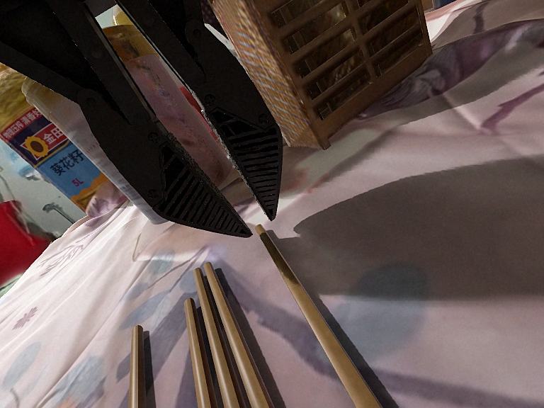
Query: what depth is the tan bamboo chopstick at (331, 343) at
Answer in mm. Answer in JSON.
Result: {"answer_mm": 79}
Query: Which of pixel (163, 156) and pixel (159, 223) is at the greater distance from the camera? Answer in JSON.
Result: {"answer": "pixel (159, 223)"}
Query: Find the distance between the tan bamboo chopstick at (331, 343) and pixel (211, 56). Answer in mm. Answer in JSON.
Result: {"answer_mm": 114}
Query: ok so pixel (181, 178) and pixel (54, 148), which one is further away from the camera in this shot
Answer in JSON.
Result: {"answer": "pixel (54, 148)"}
